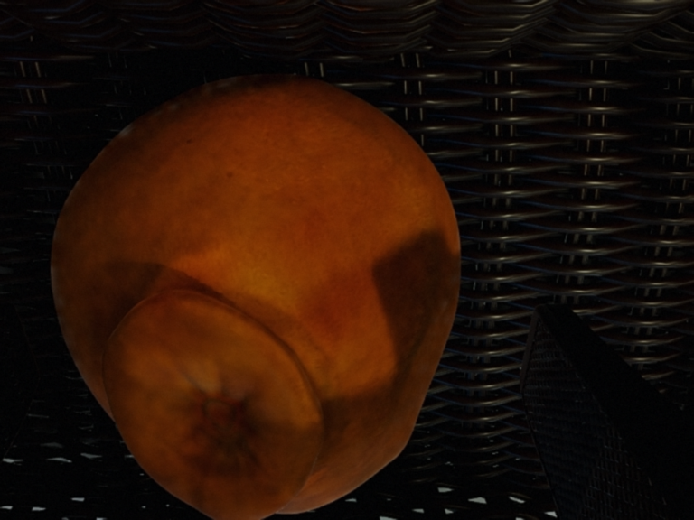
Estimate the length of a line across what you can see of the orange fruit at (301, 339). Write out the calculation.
Physical span ≈ 7.5 cm
Edges: (152, 109), (384, 466)
Span in the image = √((384 - 152)² + (466 - 109)²) = 426 px
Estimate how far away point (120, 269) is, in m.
0.095
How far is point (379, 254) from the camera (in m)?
0.109
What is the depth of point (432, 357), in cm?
13.1
